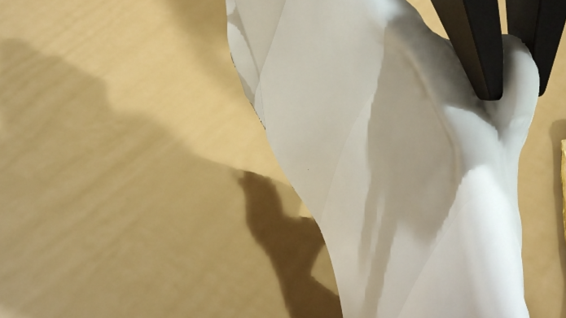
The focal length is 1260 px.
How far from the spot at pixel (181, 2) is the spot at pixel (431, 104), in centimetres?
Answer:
It comes to 26.0 centimeters.
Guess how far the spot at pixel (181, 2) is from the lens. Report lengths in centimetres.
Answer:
Roughly 60.8 centimeters.
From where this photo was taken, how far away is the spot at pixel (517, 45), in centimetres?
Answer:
About 36.5 centimeters from the camera.
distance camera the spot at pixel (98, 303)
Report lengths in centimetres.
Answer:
The camera is 46.7 centimeters from the spot at pixel (98, 303).
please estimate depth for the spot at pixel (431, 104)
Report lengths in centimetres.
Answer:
Somewhere near 37.3 centimeters.
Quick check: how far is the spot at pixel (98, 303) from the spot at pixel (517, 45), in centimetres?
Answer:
I'd say 19.2 centimeters.
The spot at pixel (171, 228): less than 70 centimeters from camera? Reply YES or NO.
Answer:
YES.
